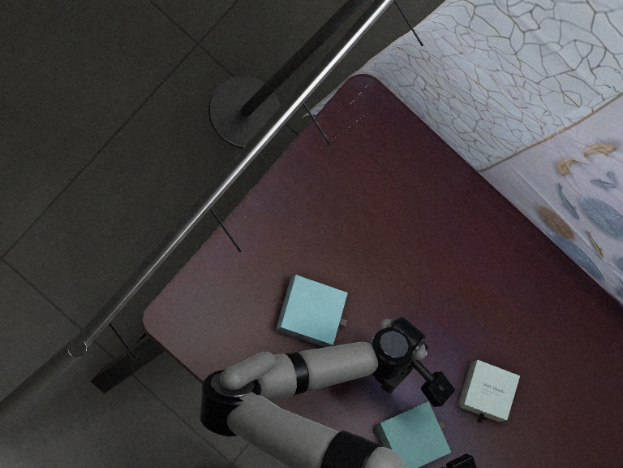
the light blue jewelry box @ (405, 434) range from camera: 12.5 feet
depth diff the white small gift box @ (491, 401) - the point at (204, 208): 3.7 feet
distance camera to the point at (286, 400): 12.5 feet
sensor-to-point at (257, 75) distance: 15.4 feet
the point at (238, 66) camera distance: 15.4 feet
